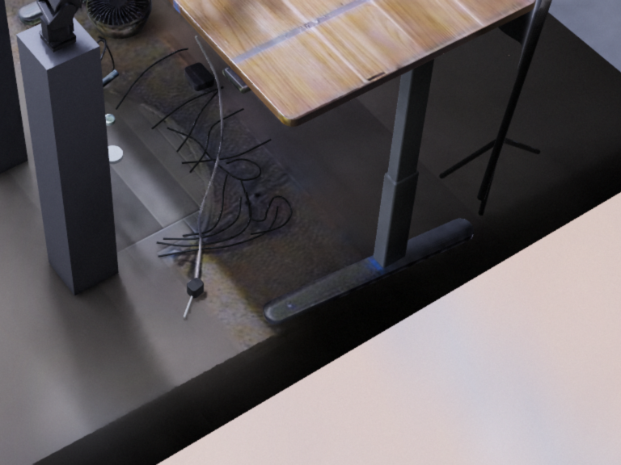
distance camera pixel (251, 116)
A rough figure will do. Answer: 4.5 metres.
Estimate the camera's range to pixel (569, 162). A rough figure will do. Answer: 4.4 metres.
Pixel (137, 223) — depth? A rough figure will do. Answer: 4.2 metres.
